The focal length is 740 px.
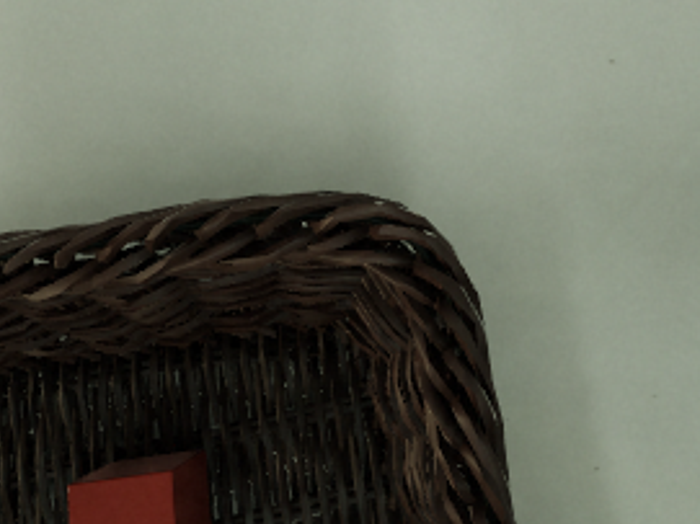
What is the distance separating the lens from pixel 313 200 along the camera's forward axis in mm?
182

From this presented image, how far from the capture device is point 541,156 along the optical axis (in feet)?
0.80

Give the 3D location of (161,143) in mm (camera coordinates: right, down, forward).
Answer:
(-64, -43, 258)

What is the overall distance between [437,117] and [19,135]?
0.15 meters

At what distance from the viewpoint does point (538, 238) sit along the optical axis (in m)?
0.24

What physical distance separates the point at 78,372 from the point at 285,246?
0.10 m

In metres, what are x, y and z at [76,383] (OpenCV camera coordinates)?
(-0.085, 0.035, 0.250)

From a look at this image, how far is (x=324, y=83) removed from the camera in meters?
0.25

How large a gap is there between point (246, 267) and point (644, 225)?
132 mm

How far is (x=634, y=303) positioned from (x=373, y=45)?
0.12m

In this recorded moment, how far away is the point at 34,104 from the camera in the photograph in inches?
10.37

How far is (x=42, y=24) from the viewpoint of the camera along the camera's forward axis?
263 mm

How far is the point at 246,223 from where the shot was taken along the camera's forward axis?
0.618 feet

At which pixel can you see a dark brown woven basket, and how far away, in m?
(241, 303), 0.222 m

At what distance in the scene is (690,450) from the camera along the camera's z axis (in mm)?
239
